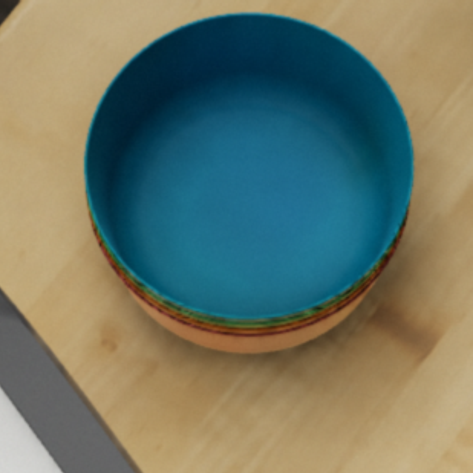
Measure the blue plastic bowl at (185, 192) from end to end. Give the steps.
True size ≈ 11.7 cm
Edges: (136, 279), (362, 53)
Size in the image = √((362 - 136)² + (279 - 53)²) = 320 px
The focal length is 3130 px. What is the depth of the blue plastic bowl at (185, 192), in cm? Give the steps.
Depth = focal length · true size / size in the image = 3130 · 11.7 / 320 = 114.4 cm
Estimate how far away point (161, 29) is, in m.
1.202
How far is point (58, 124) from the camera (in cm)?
119.0
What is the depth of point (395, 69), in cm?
119.9
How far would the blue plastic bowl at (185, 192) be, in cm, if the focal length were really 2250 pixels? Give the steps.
Depth = focal length · true size / size in the image = 2250 · 11.7 / 320 = 82.3 cm
